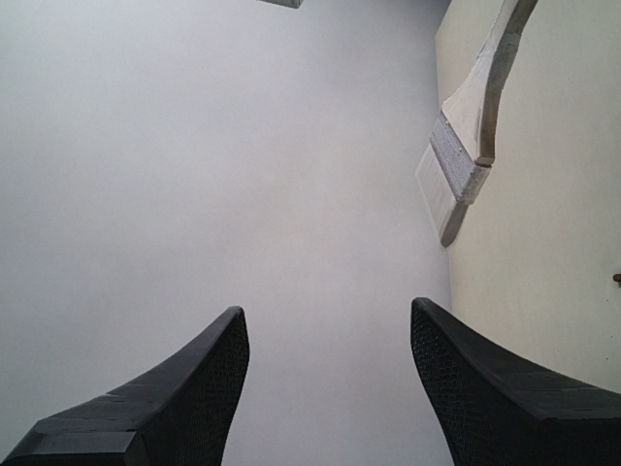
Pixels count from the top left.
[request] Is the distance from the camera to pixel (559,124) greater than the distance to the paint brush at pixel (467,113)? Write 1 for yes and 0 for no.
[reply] 1
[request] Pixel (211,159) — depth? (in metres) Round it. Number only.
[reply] 0.61
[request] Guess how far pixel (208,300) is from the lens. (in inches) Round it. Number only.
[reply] 20
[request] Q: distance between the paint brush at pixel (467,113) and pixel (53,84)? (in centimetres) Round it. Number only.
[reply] 77
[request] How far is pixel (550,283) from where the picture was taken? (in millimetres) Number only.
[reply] 335
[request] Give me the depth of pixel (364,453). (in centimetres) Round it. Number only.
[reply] 44
